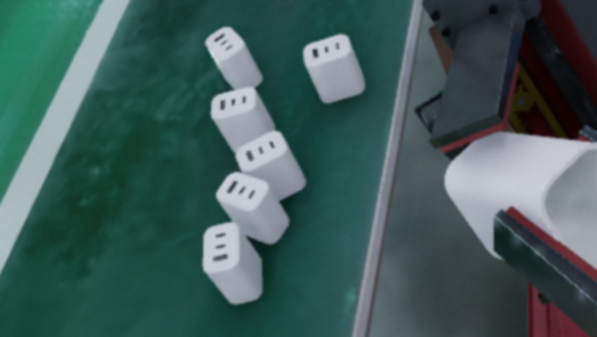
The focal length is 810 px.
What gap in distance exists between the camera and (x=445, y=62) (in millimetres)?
1306

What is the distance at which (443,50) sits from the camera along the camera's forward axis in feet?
4.333

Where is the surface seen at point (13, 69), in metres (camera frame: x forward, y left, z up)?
(0.944, 0.337, 0.117)

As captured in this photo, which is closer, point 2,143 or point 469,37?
point 469,37

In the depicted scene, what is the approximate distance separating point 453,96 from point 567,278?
7.6 cm

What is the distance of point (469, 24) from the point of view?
0.311 meters

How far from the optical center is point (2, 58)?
0.965m

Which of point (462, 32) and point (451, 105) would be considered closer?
point (451, 105)

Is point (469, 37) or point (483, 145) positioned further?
point (469, 37)

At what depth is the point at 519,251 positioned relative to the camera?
243 millimetres

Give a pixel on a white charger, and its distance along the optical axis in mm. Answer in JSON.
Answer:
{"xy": [243, 204], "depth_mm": 637}

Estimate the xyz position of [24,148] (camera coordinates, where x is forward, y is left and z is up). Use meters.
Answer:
(0.849, 0.290, 0.021)

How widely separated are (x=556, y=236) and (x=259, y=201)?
41.3cm

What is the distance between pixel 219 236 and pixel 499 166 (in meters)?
0.412

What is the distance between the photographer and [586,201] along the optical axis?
26.8 cm

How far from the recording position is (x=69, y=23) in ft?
3.163

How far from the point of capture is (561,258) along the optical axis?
231mm

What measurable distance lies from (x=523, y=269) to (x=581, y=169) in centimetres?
3.7
